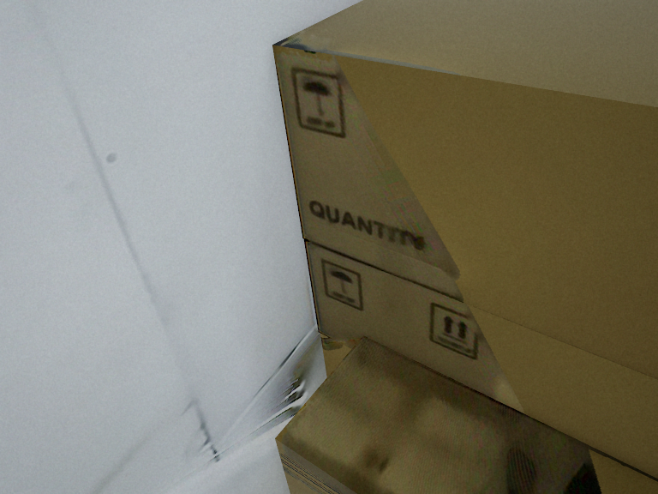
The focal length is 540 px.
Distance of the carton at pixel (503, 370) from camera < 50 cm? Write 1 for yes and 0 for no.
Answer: 0
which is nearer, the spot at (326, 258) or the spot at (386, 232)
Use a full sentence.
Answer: Of the spot at (326, 258) and the spot at (386, 232), the camera is closer to the spot at (386, 232).
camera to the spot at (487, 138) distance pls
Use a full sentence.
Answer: The depth of the spot at (487, 138) is 52.4 cm.
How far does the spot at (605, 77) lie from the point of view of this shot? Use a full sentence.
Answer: The spot at (605, 77) sits 47.0 cm from the camera.
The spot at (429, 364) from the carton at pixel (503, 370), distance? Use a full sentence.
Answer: distance from the spot at (429, 364) to the carton at pixel (503, 370) is roughly 12.1 cm
